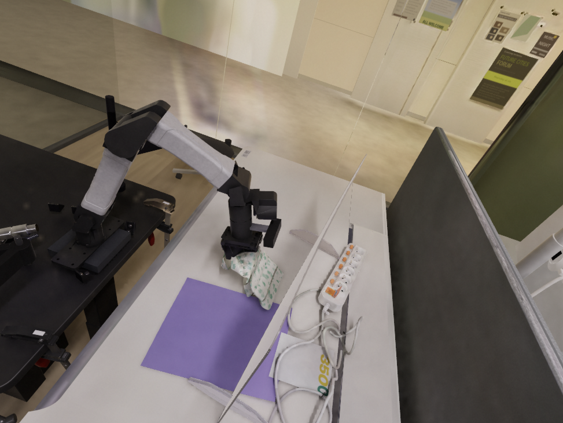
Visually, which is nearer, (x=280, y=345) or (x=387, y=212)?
(x=280, y=345)

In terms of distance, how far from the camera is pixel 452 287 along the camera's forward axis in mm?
791

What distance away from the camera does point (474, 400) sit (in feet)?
1.953

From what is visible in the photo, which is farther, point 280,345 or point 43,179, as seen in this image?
point 43,179

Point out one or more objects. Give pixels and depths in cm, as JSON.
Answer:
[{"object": "white cables", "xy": [300, 389], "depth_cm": 72.9}, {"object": "green patterned cloth", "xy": [258, 282], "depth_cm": 86.7}, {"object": "transparent screen", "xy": [224, 396], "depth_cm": 64.2}, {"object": "white power strip", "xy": [334, 292], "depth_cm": 92.2}]

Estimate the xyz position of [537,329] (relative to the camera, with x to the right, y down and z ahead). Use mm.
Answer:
(430, 197, 514)

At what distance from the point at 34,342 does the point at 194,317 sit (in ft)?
1.110

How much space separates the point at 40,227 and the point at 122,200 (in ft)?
0.786

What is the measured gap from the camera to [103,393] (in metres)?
0.630

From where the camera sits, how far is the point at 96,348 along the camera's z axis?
0.690 m

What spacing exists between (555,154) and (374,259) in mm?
1345

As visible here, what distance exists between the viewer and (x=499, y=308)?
611 millimetres

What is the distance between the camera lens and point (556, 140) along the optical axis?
1686mm

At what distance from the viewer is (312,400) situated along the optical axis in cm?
72.4

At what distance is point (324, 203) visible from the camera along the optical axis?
1357 millimetres

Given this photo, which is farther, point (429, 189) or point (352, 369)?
point (429, 189)

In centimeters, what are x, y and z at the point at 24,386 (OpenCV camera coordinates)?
(-93.1, 63.0, 109.4)

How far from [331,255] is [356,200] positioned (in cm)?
42.5
